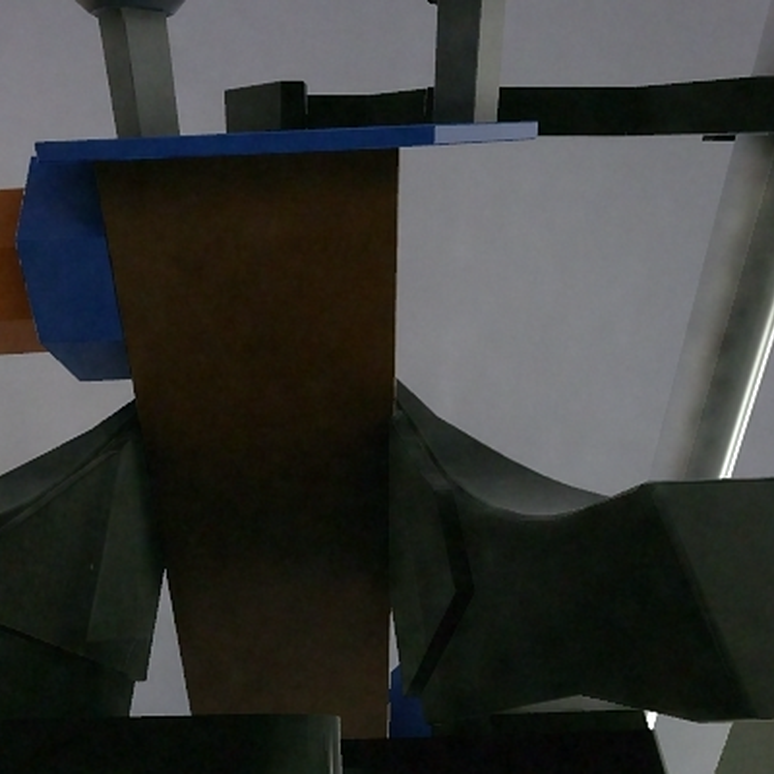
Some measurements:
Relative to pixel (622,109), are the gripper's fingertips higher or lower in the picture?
The gripper's fingertips are lower in the picture.

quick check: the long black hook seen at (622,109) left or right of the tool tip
Right, as far as I can tell.

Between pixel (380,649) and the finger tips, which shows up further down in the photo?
In the photo, pixel (380,649) appears further down.

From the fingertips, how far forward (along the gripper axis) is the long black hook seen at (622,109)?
Approximately 3.9 cm.

